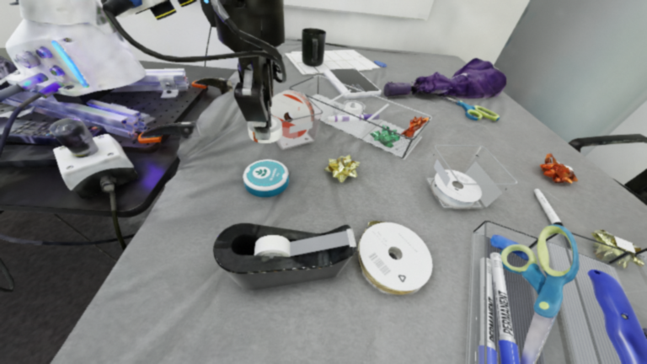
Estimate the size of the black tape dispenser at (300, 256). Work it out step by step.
Actual size ≈ 15.1 cm
Opposite edges: (213, 256), (351, 256)
Size in pixels = 351 - 213 = 138 px
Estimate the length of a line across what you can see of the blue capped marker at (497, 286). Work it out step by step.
Actual size ≈ 11.3 cm
Opposite edges: (492, 252), (507, 340)
Size in pixels = √((507 - 492)² + (340 - 252)²) = 89 px
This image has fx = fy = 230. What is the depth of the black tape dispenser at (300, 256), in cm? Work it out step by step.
Depth = focal length × actual size / size in pixels = 230 × 15.1 / 138 = 25.2 cm
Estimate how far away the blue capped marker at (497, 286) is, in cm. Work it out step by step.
Depth = focal length × actual size / size in pixels = 230 × 11.3 / 89 = 29.2 cm
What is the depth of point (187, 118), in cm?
54.8
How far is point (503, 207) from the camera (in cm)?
42.8
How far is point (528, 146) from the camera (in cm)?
59.1
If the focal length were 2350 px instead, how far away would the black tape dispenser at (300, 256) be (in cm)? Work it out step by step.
Depth = focal length × actual size / size in pixels = 2350 × 15.1 / 138 = 257.1 cm
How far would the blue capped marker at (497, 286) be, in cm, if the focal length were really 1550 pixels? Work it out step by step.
Depth = focal length × actual size / size in pixels = 1550 × 11.3 / 89 = 196.8 cm
